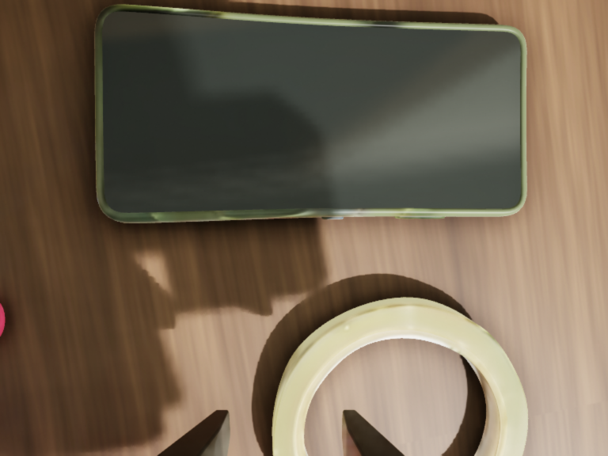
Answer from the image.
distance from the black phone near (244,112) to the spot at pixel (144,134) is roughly 37 mm
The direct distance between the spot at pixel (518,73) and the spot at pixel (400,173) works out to 63 mm.
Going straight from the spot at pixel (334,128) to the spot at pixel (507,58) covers 75 mm.
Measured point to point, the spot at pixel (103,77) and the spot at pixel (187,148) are 38 mm apart.
